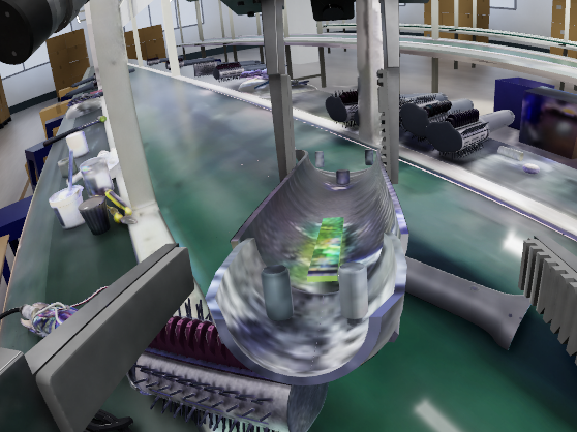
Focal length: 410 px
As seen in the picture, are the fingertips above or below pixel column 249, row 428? above
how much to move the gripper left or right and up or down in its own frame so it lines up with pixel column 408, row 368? right by 4.3 centimeters / down by 16.8 centimeters
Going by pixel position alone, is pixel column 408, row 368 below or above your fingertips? below
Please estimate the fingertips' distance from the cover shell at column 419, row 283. 31.1 centimeters
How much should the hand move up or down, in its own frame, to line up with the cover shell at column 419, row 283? down by 13.2 centimeters
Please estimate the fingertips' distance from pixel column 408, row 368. 25.3 centimeters
